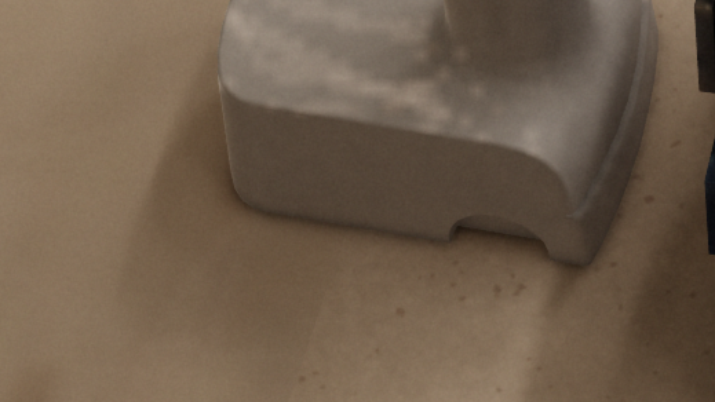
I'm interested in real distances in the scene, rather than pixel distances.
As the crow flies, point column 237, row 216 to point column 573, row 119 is 0.49 metres.
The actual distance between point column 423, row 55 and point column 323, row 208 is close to 0.26 metres.
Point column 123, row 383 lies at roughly 3.55 metres from the camera.
